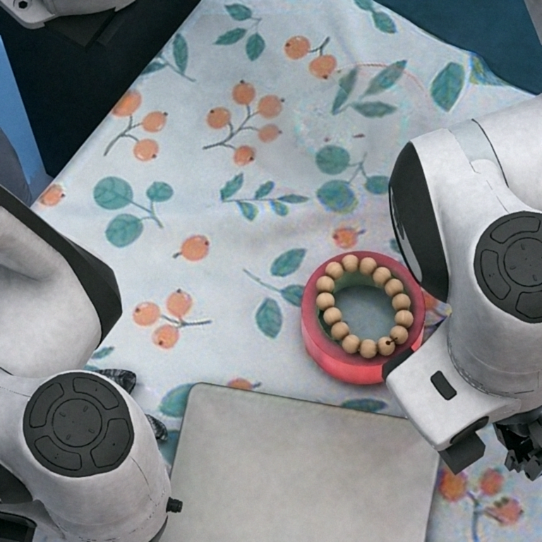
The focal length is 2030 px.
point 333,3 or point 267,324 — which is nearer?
point 267,324

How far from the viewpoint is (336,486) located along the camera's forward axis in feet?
5.32

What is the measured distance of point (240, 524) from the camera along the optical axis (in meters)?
1.61

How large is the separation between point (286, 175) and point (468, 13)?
225 mm

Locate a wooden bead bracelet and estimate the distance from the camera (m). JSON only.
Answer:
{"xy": [348, 344], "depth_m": 1.624}

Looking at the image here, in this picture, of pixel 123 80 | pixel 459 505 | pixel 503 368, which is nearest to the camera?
pixel 503 368

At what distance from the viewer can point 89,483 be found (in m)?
1.29

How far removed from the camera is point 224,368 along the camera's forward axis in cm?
167.8

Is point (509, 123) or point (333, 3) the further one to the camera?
point (333, 3)

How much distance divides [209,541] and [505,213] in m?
0.45

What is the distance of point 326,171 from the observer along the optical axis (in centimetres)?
174.4

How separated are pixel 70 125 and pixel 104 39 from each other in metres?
0.26

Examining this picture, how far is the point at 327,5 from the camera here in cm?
180.6

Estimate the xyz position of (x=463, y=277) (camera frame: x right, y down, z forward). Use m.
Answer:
(0.123, 0.004, 1.297)

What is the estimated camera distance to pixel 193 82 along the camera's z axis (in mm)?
1781

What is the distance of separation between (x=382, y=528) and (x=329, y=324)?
0.17m

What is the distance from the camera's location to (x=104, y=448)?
128.8 centimetres

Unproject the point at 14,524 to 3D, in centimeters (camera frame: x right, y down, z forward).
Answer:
(-18.4, 18.1, 145.0)
